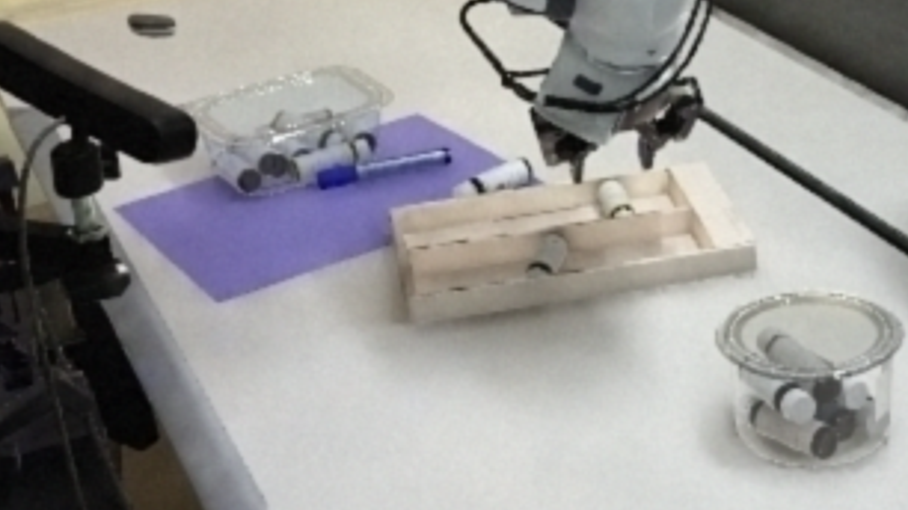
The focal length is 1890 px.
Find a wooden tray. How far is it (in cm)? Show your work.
Position in the image: (636, 247)
Endpoints: (398, 266), (738, 214)
Size in pixels = √((738 - 398)² + (266 - 214)²) = 344 px
True size ≈ 28.8 cm
Distance from the camera = focal length × true size / size in pixels = 1890 × 28.8 / 344 = 158.2 cm
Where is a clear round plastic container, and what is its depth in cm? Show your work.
Position in the image: (850, 407)
Endpoints: (736, 422), (889, 390)
Size in pixels = √((889 - 736)² + (422 - 390)²) = 156 px
True size ≈ 10.8 cm
Distance from the camera = focal length × true size / size in pixels = 1890 × 10.8 / 156 = 130.8 cm
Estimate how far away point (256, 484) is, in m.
1.311
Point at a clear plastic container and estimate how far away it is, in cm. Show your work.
Position in the image: (292, 126)
Endpoints: (208, 153), (388, 104)
Size in pixels = √((388 - 208)² + (153 - 104)²) = 187 px
True size ≈ 17.7 cm
Distance from the camera = focal length × true size / size in pixels = 1890 × 17.7 / 187 = 178.9 cm
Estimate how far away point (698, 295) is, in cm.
152.3
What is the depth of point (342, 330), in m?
1.514
